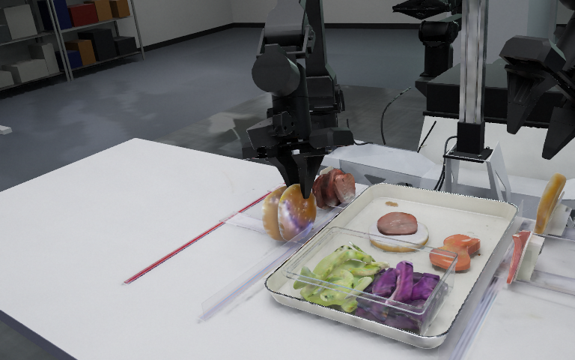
Operator: Quick one: the sesame top bun at column 296, row 209 or the clear plastic holder at column 476, row 292, which is farther out from the camera?
Robot: The sesame top bun
Operator: Distance between the clear plastic holder at column 476, row 292 and the reddish-brown meat patty at column 394, row 219 please
I need it in metres. No need to be exact.
Robot: 0.21 meters
Operator: From where this photo was taken, how far away is the lettuce leaf at column 334, row 257? I need it in metres. No need to be exact.
Robot: 0.78 meters
